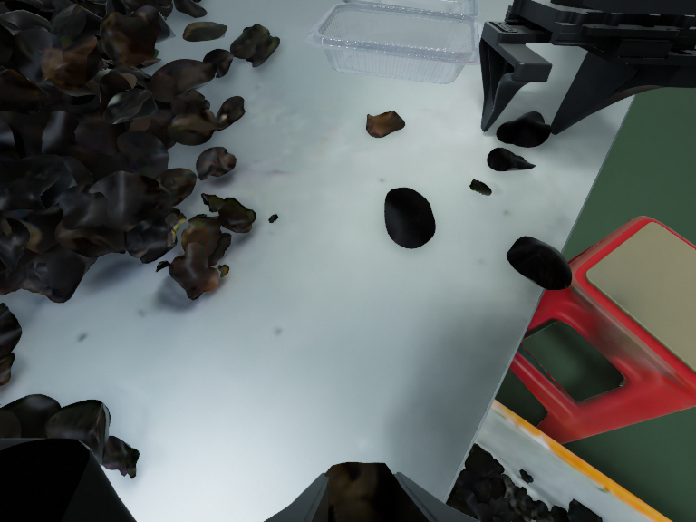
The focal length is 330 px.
Where along the depth axis is the spot at (134, 496), counting from the camera?
=> around 17.4 centimeters
Report the depth value at the loose mushroom at (515, 130).
=> around 31.1 centimeters
The spot at (235, 314) nearer to the lens than the spot at (104, 156)? Yes or no?
=> yes
distance camera the spot at (575, 129)
=> around 32.4 centimeters
Is it the case that the spot at (255, 187) is closer to the camera than the spot at (656, 460)? Yes or no?
=> yes
Work out how far the spot at (107, 185) is from the camera's viewpoint.
=> around 22.9 centimeters
